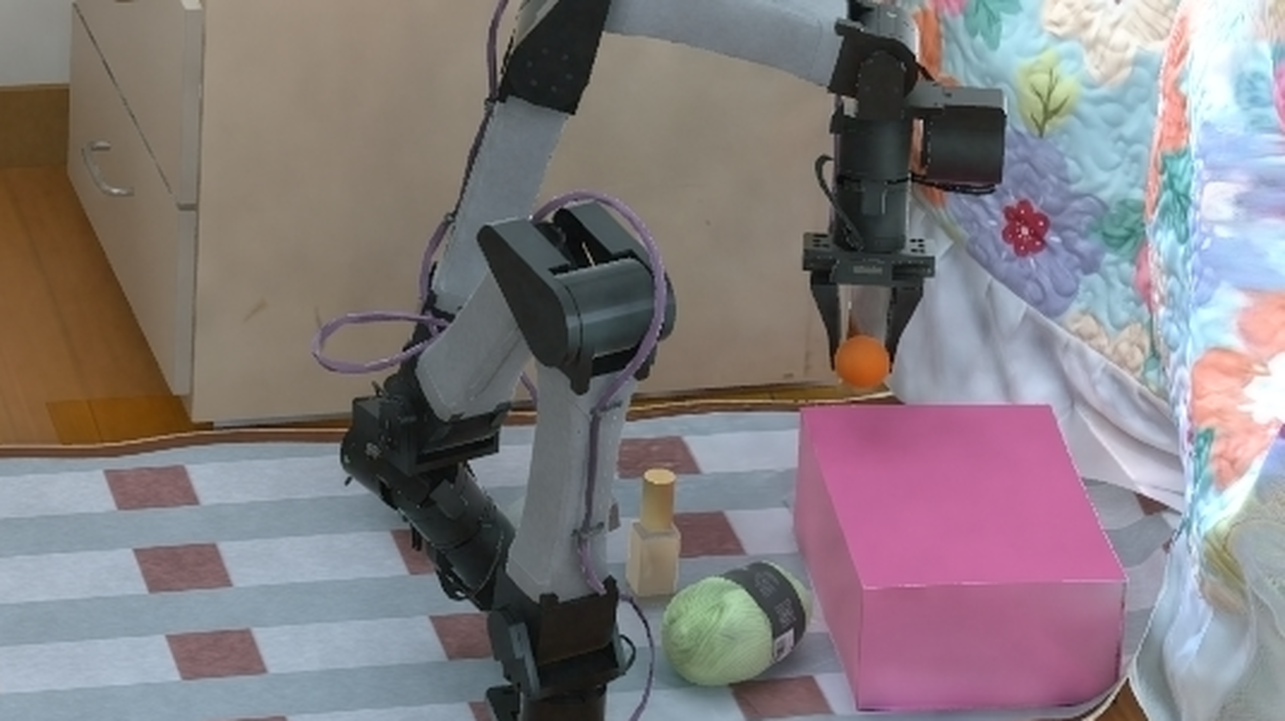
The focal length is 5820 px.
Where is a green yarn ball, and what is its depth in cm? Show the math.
Location: (763, 621)
Opposite edges: (666, 658), (805, 589)
Span in the image = sqrt((805 - 666)^2 + (658 - 589)^2) = 155 px
Physical span ≈ 12.2 cm
Depth = focal length * physical span / span in the image = 5820 * 12.2 / 155 = 458.1 cm
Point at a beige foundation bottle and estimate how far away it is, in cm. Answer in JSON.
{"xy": [648, 554], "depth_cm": 451.3}
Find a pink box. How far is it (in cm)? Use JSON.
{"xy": [996, 616], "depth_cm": 438.8}
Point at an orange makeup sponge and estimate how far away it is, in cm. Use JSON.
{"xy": [873, 367], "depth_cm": 449.8}
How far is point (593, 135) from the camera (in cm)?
472.7
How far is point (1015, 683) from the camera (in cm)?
442.0
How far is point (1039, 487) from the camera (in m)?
4.510
